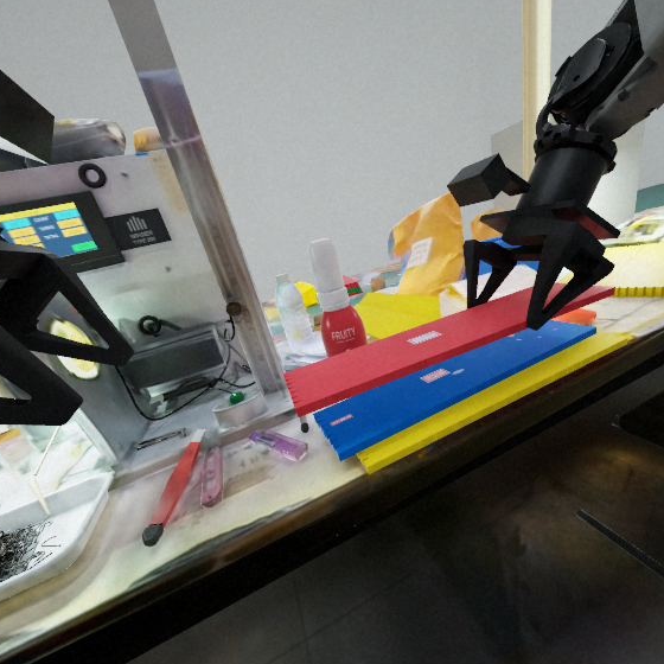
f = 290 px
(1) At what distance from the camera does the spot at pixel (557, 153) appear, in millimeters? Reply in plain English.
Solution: The z-distance from the camera to the spot at pixel (557, 153) is 260 mm.
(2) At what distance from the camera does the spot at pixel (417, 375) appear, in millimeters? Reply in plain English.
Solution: The z-distance from the camera to the spot at pixel (417, 375) is 326 mm.
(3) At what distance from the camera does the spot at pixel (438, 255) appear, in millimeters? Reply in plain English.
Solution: The z-distance from the camera to the spot at pixel (438, 255) is 560 mm.
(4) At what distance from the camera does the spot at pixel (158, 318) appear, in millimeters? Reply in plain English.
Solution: The z-distance from the camera to the spot at pixel (158, 318) is 419 mm.
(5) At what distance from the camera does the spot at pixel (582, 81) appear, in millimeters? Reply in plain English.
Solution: The z-distance from the camera to the spot at pixel (582, 81) is 248 mm.
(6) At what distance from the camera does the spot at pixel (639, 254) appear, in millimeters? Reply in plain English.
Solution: The z-distance from the camera to the spot at pixel (639, 254) is 567 mm.
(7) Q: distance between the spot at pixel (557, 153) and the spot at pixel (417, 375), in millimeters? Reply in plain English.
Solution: The spot at pixel (557, 153) and the spot at pixel (417, 375) are 242 mm apart.
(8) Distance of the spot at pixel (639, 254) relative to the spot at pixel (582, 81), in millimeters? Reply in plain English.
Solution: The straight-line distance between the spot at pixel (582, 81) and the spot at pixel (639, 254) is 524 mm.
